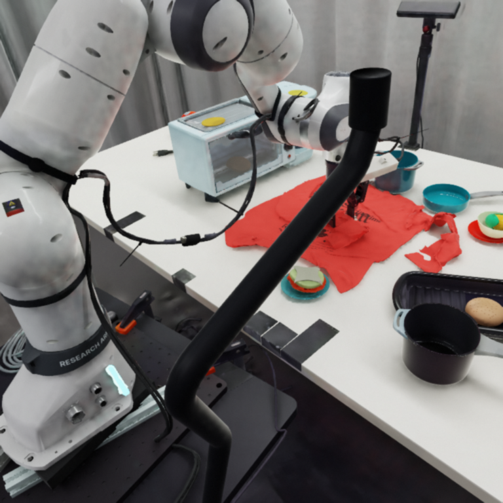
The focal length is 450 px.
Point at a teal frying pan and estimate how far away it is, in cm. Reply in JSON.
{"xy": [442, 199], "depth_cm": 118.6}
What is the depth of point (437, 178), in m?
1.283
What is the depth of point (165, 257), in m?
1.095
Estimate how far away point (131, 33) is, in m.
0.506
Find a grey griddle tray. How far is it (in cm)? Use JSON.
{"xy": [235, 113], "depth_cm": 130.1}
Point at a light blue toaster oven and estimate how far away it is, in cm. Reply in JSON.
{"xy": [201, 160], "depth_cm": 121.3}
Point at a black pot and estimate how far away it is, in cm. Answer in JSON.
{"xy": [437, 350], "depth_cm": 78.6}
